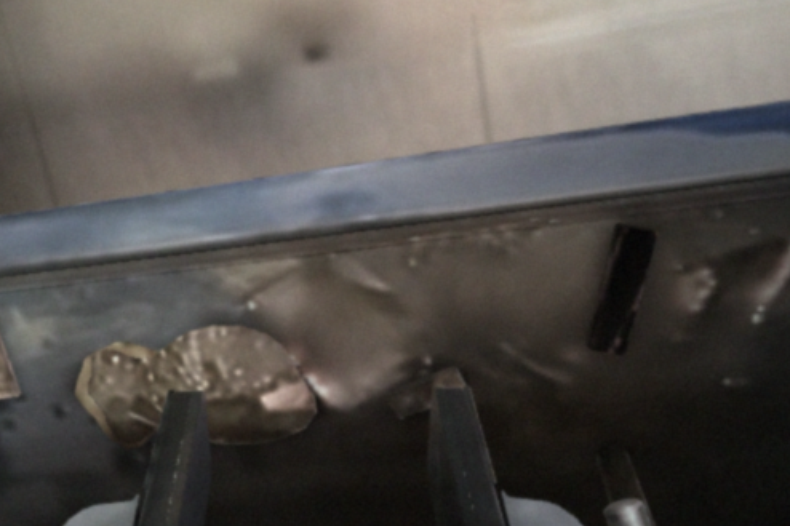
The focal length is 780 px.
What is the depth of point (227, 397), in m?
0.400
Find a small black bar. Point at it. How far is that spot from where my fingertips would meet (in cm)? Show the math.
Where the fingertips would meet: at (318, 422), depth ≈ 15.2 cm
Small black bar: at (624, 288), depth ≈ 35.3 cm
Forward = object depth - fingertip depth = 35.3 - 15.2 = 20.1 cm
Right of the fingertips ≈ 14.0 cm
Down from the fingertips ≈ -1.1 cm
Total distance = √(forward² + right² + down²) = √(20.1² + 14.0² + (-1.1)²) = 24.5 cm
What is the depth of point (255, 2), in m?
0.847
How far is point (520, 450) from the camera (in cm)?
39.3
